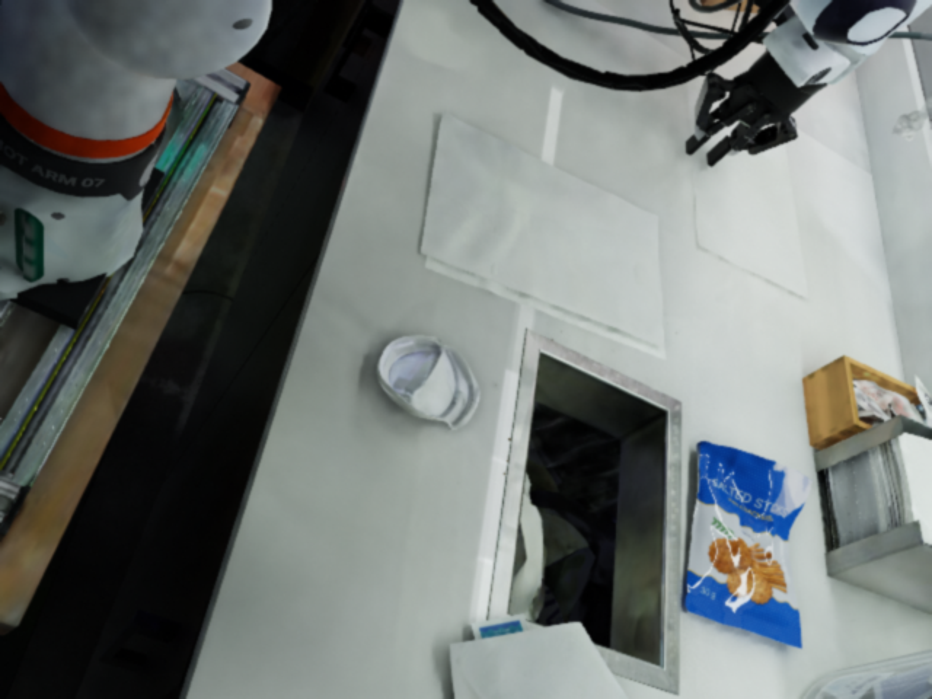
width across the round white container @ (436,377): 3.6 inches
